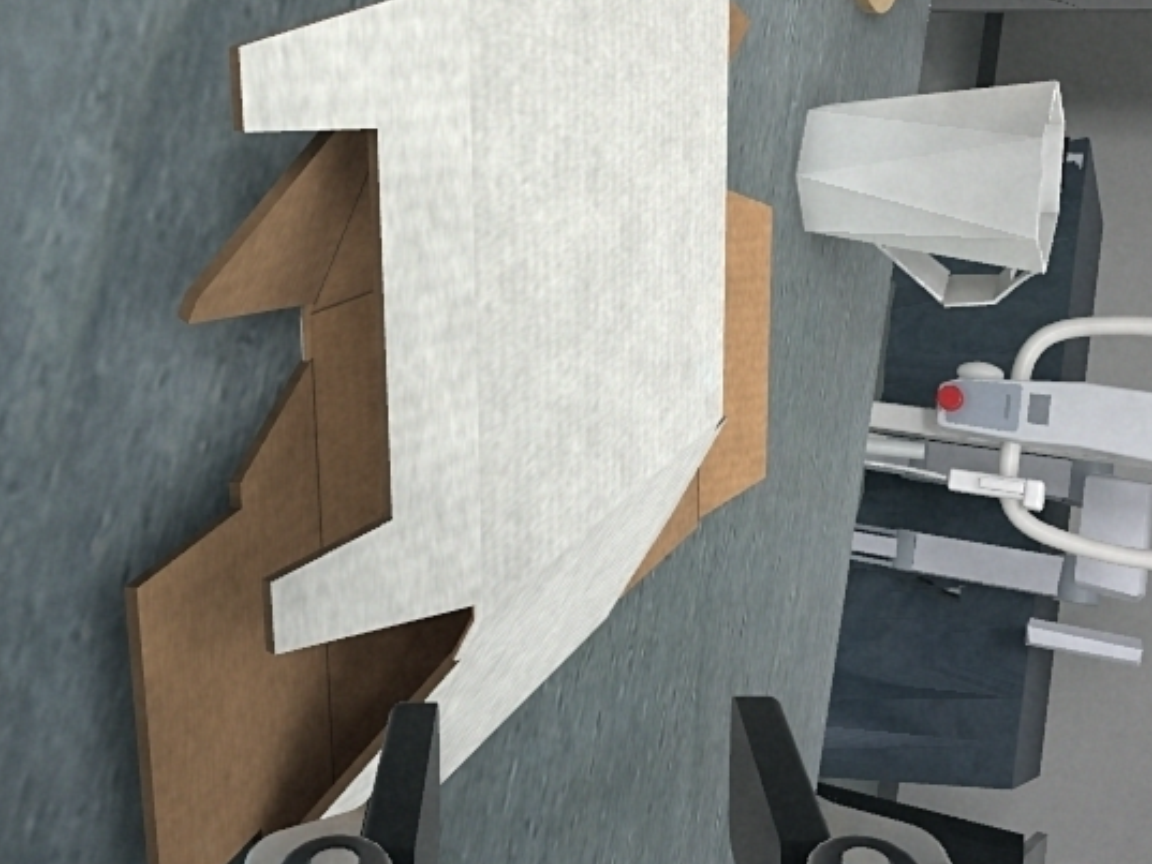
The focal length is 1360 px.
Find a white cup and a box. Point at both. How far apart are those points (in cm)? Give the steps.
White cup: pixel (940, 200), depth ~ 56.5 cm
Box: pixel (397, 528), depth ~ 25.3 cm
Offset in the image plane ~ 20.9 cm
Depth offset = 56.5 - 25.3 = 31.2 cm
Straight-line distance = sqrt(offset in the image plane**2 + depth offset**2) = sqrt(20.9**2 + 31.2**2) = 37.6 cm
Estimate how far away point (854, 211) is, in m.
0.589
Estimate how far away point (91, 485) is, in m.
0.233
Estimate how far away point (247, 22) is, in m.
0.260
